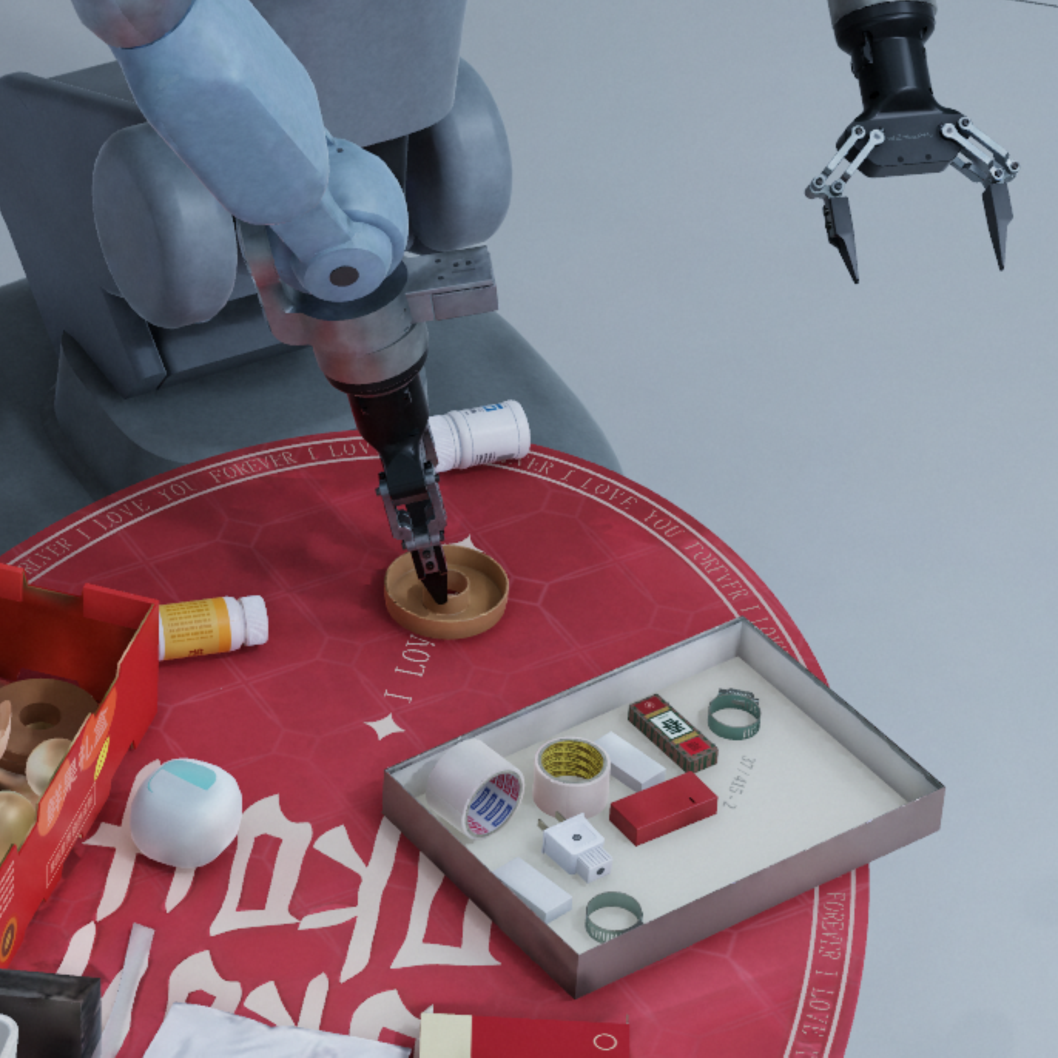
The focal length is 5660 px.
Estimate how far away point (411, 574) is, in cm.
380.1
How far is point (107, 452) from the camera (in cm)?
409.6
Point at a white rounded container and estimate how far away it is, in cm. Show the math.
Location: (187, 824)
Endpoints: (132, 800), (238, 826)
Size in the image = √((238 - 132)² + (826 - 800)²) = 109 px
True size ≈ 7.0 cm
Depth = focal length × true size / size in the image = 5660 × 7.0 / 109 = 363.5 cm
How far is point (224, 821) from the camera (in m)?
3.543
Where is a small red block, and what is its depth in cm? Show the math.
Location: (696, 802)
Endpoints: (615, 827), (710, 789)
Size in the image = √((710 - 615)² + (827 - 789)²) = 102 px
True size ≈ 6.7 cm
Depth = focal length × true size / size in the image = 5660 × 6.7 / 102 = 371.8 cm
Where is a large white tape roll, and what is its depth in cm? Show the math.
Location: (488, 779)
Endpoints: (448, 823), (501, 756)
Size in the image = √((501 - 448)² + (823 - 756)²) = 85 px
True size ≈ 5.4 cm
Depth = focal length × true size / size in the image = 5660 × 5.4 / 85 = 359.6 cm
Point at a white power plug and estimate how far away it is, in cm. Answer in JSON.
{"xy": [577, 852], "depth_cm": 355.2}
